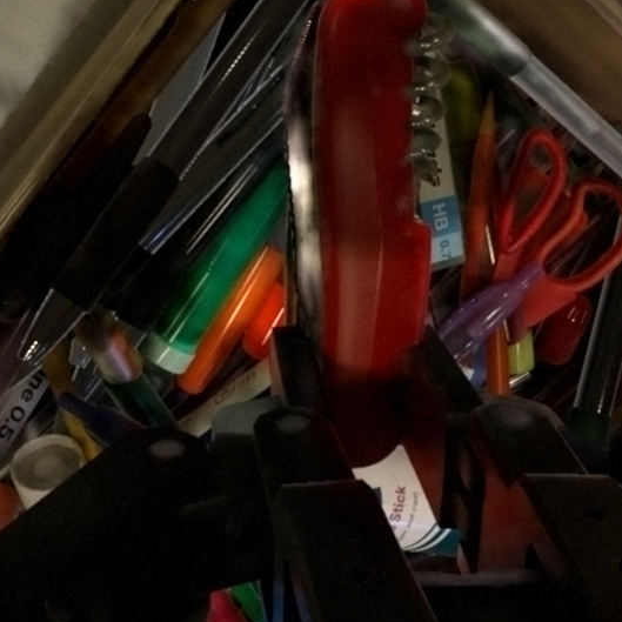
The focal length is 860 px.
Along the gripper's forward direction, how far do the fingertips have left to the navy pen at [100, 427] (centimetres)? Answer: Roughly 4.1 centimetres.
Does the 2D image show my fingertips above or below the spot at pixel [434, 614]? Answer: In the 2D image, the fingertips are above the spot at pixel [434, 614].
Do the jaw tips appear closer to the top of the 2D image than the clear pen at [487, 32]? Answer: No.
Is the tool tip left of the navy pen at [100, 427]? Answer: no
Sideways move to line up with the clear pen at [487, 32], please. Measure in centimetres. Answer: Approximately 4.0 centimetres to the right.
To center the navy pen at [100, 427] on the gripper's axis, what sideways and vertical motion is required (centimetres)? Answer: The gripper should go 5.5 centimetres to the left and 3.2 centimetres down.
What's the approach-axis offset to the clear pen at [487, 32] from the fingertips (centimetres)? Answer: Around 5.5 centimetres forward.
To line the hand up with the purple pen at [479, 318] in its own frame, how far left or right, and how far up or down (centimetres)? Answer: To center the purple pen at [479, 318] on the tool axis, the gripper moves 5.0 centimetres to the right and 1.5 centimetres down.
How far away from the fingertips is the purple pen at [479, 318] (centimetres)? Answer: It's 8.8 centimetres.
